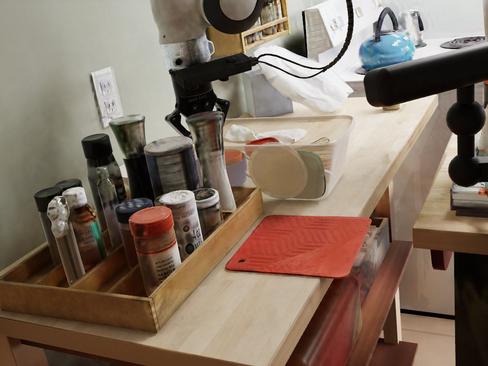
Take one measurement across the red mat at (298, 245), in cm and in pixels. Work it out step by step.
True size: about 18.7 cm
Edges: (242, 244), (360, 248)
Apparent size = sqrt((360 - 242)^2 + (248 - 244)^2) = 118 px
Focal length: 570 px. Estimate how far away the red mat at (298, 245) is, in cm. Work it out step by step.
Depth = focal length * true size / apparent size = 570 * 18.7 / 118 = 90.3 cm
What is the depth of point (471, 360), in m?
1.34
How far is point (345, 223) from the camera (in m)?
0.93
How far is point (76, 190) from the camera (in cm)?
81.5
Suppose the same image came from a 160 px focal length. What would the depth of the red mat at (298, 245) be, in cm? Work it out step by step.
Depth = focal length * true size / apparent size = 160 * 18.7 / 118 = 25.4 cm
